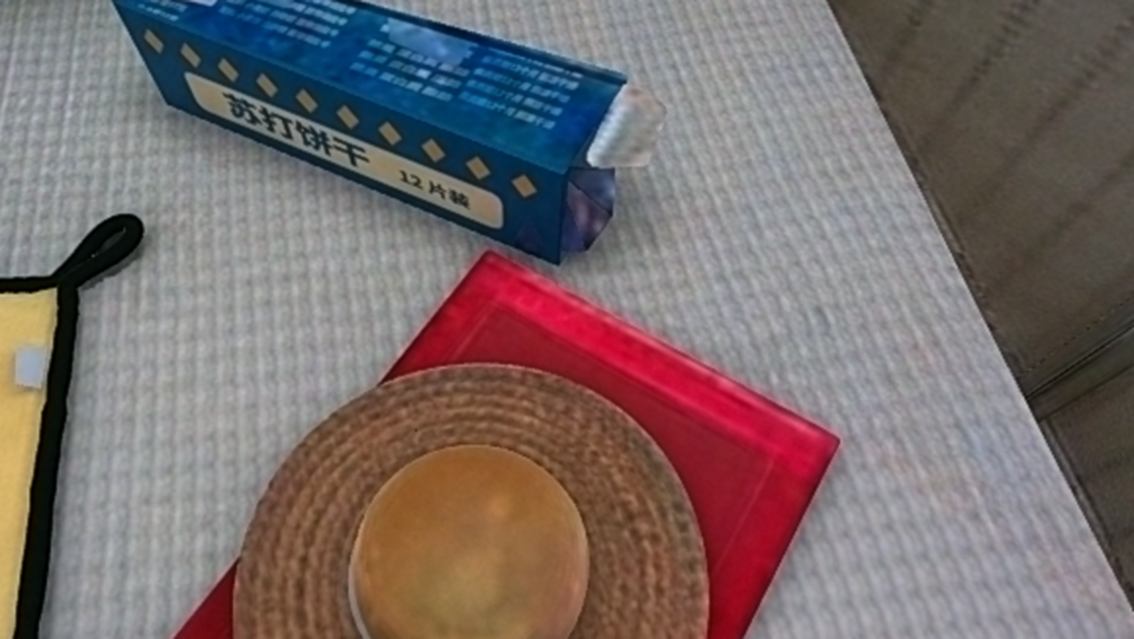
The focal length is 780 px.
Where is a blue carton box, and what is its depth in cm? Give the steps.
Position in the image: (453, 151)
Edges: (341, 176), (408, 13)
Size in pixels = sqrt((408 - 341)^2 + (176 - 13)^2) = 176 px
True size ≈ 7.5 cm
Distance from the camera = focal length * true size / size in pixels = 780 * 7.5 / 176 = 33.2 cm
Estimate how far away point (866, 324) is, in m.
0.317
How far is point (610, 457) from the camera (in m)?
0.277
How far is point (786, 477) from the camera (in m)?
0.278
